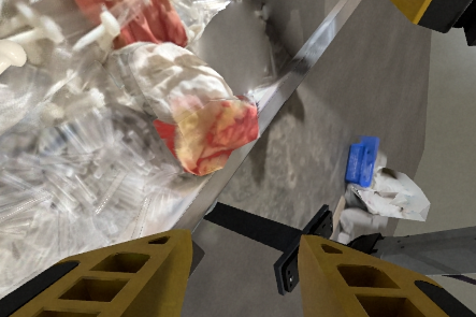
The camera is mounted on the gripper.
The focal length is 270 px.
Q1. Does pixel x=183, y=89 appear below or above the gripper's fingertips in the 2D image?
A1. above

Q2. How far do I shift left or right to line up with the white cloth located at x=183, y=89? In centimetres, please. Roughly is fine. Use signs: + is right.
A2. -7

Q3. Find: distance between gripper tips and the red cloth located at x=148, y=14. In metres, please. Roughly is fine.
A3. 0.23

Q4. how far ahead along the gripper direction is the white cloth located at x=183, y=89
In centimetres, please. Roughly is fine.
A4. 19

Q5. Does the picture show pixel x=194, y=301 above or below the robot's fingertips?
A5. below

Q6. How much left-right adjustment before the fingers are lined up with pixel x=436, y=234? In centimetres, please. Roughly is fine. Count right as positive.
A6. 27

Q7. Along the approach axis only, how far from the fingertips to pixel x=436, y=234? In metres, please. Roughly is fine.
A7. 0.24

